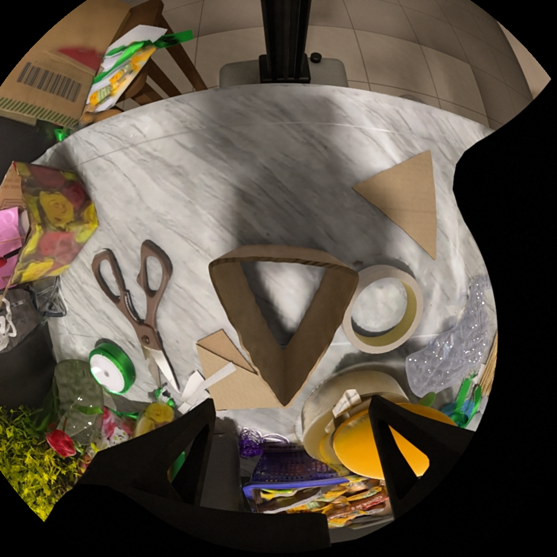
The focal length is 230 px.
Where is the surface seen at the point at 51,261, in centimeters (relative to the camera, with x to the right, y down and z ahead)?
(-27.8, -2.1, 18.8)

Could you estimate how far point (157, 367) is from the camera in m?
0.26

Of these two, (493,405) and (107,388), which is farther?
(107,388)

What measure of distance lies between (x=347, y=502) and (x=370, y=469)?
143 millimetres

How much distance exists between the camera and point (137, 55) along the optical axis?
16.8 cm

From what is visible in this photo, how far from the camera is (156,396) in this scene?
26.9 cm

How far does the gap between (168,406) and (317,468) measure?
0.23 metres

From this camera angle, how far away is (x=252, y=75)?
0.59m

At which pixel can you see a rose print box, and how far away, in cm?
[48,202], 15.0 cm

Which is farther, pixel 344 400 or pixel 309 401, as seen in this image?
pixel 309 401

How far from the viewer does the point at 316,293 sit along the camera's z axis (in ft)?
0.77

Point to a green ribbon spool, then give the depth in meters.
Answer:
[109,363], 0.241 meters

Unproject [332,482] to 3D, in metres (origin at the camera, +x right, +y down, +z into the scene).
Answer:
(0.072, 0.272, 0.222)

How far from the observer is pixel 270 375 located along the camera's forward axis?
180mm

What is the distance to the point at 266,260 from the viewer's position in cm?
14.3

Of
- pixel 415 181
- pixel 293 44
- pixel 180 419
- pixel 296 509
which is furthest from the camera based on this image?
pixel 293 44

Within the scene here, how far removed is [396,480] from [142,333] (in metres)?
0.28

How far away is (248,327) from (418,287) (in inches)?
6.86

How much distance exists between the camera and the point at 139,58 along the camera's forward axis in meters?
0.17
